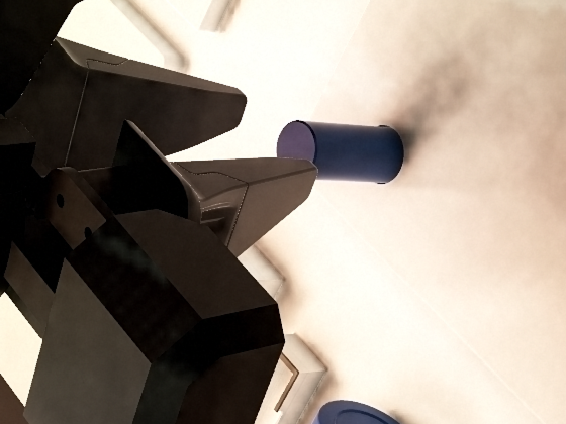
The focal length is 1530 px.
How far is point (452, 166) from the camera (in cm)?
42.8
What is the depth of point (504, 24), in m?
0.413
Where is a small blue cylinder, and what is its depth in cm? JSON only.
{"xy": [358, 159], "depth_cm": 42.6}
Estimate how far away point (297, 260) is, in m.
0.489
